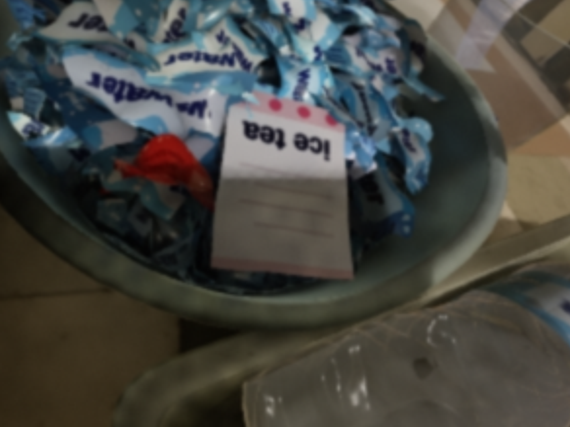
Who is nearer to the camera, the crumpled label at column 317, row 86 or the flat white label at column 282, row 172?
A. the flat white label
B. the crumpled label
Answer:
A.
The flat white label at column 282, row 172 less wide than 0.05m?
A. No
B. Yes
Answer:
A.
